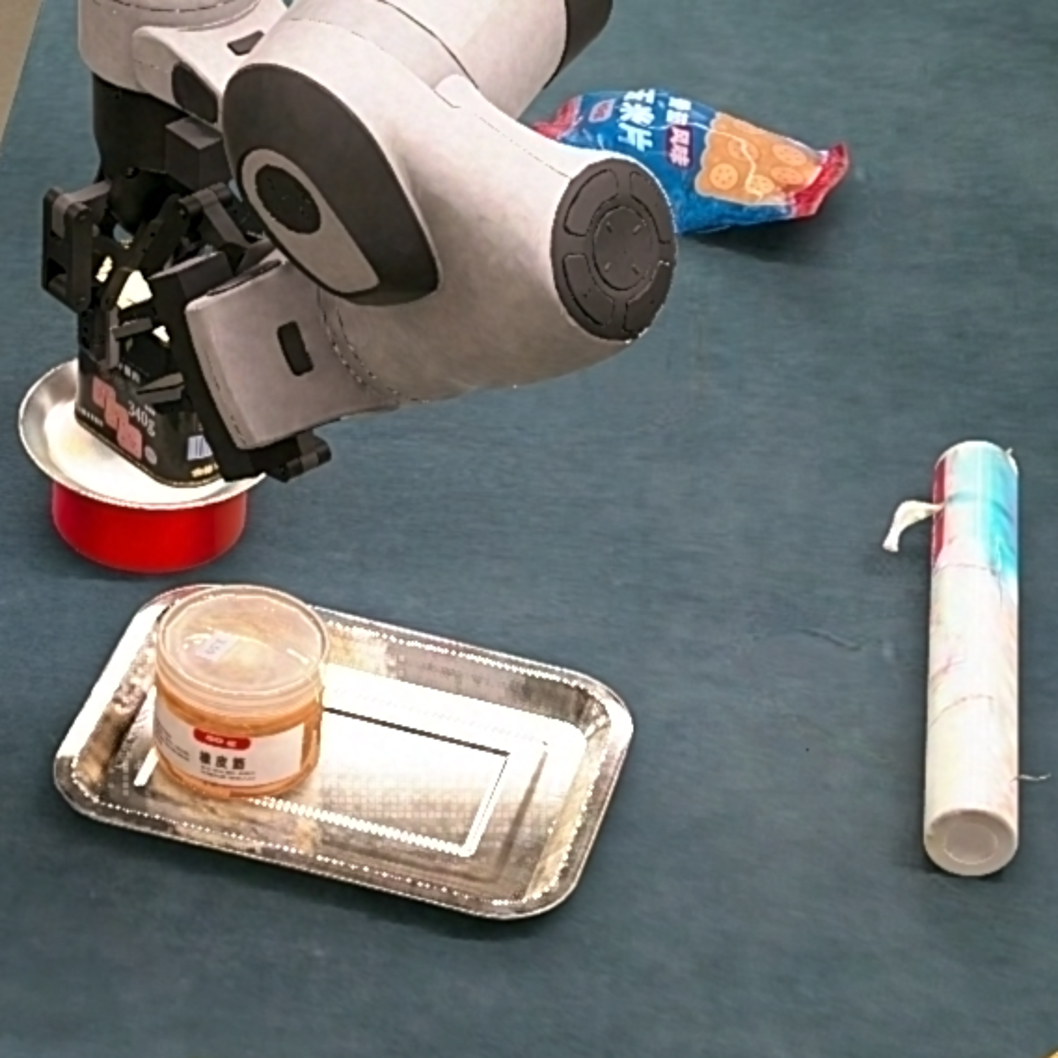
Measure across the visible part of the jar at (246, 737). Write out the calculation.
True size ~ 8.2 cm
Edges: (153, 733), (321, 742)
Apparent size = sqrt((321 - 153)**2 + (742 - 733)**2) = 168 px
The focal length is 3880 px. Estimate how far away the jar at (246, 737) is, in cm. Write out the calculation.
Distance from the camera = focal length * true size / apparent size = 3880 * 8.2 / 168 = 189.4 cm
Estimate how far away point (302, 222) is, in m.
1.482
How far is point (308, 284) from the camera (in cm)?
155.7
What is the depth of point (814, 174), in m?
2.297
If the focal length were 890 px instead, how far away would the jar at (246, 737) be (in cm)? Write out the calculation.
Distance from the camera = focal length * true size / apparent size = 890 * 8.2 / 168 = 43.4 cm
